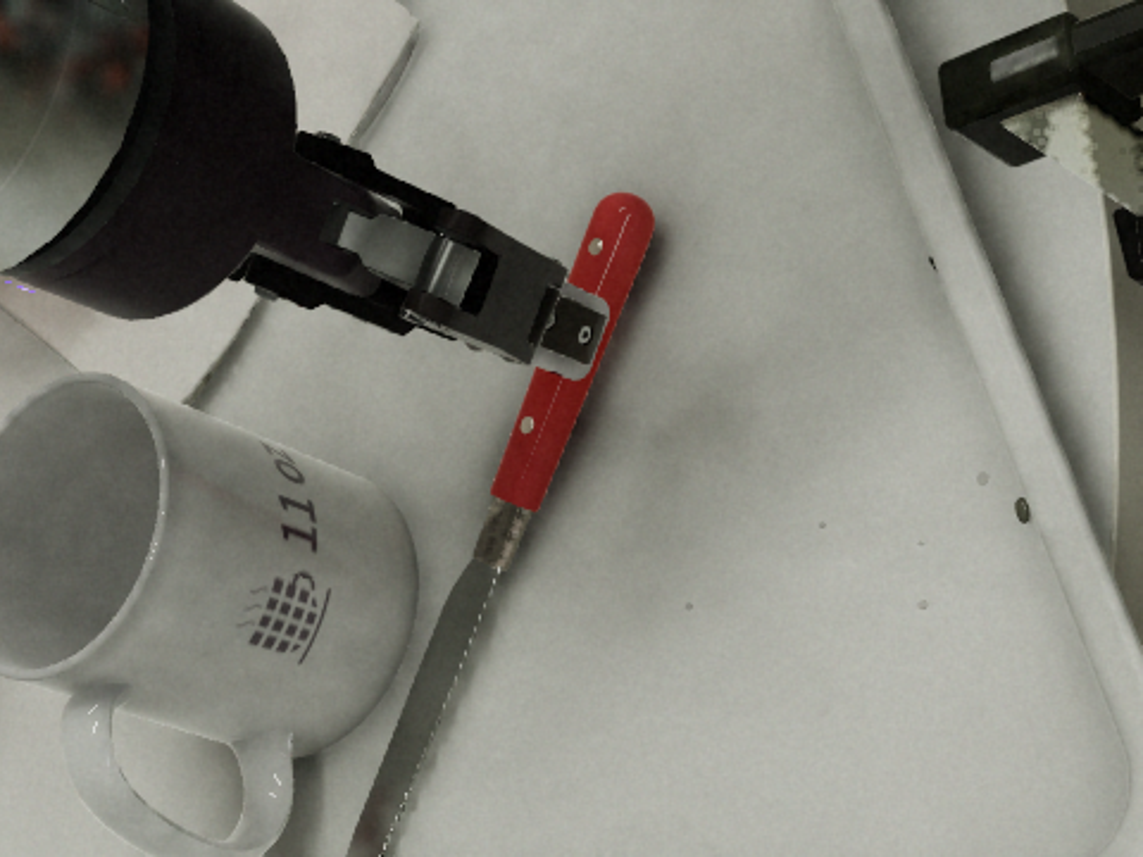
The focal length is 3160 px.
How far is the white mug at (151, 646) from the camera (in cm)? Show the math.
Real span ~ 10.5 cm
Edges: (85, 808), (242, 428)
Apparent span = sqrt((242 - 85)**2 + (808 - 428)**2) = 411 px
Distance from the camera = focal length * real span / apparent span = 3160 * 10.5 / 411 = 80.7 cm
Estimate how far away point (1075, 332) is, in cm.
73.5
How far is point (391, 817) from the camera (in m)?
0.824
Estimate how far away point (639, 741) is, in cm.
78.1
